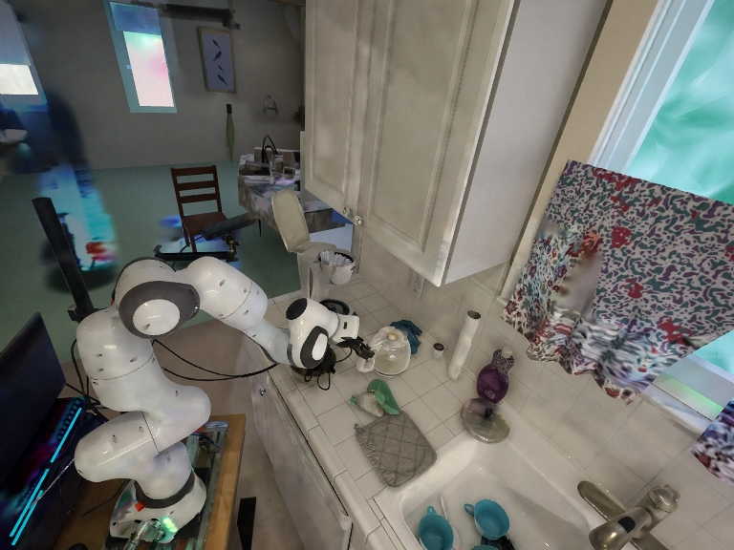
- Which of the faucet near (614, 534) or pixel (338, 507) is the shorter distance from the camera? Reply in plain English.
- The faucet near (614, 534) is the nearer one.
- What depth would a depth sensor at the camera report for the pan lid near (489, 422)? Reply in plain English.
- 42.3 inches.
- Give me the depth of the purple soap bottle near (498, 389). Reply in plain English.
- I'd say 44.0 inches.
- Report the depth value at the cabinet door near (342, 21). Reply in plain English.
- About 36.7 inches from the camera.
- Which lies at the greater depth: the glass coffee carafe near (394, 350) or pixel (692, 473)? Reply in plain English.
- The glass coffee carafe near (394, 350).
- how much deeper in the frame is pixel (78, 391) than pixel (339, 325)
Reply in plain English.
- Around 42.0 inches, I think.
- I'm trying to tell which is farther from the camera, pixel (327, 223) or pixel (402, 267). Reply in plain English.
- The farther one is pixel (327, 223).
